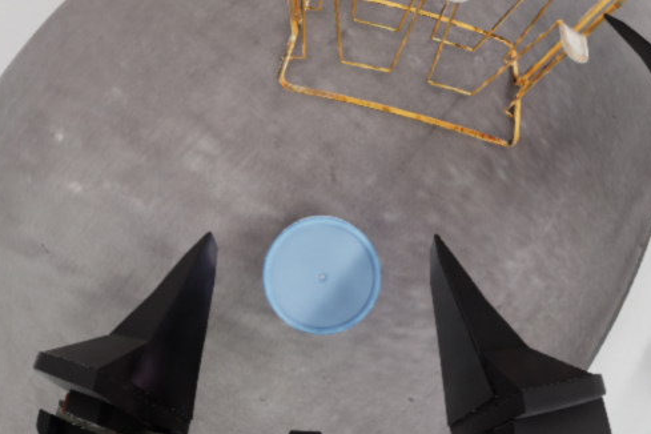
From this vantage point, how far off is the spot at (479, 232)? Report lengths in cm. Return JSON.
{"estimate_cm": 27.4}

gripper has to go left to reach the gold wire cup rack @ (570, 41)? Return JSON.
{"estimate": false}

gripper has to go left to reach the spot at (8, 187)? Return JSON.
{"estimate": true}

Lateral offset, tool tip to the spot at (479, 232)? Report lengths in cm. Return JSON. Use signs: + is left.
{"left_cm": -12.5}

